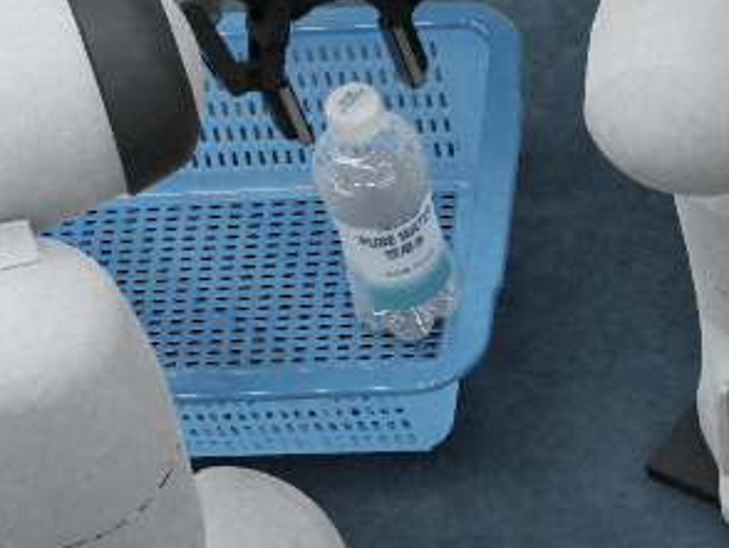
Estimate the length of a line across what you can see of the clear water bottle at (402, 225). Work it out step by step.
Physical span ≈ 5.1 cm
Edge pixels: (342, 241), (436, 217)
Span in pixels = √((436 - 342)² + (241 - 217)²) = 97 px
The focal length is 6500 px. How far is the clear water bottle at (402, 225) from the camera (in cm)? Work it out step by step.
Distance from the camera = focal length × physical span / span in pixels = 6500 × 5.1 / 97 = 341.8 cm
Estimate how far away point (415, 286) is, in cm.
343.5
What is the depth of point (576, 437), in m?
3.404
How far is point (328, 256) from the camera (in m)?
3.523
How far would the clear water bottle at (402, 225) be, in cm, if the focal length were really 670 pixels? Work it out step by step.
Distance from the camera = focal length × physical span / span in pixels = 670 × 5.1 / 97 = 35.2 cm
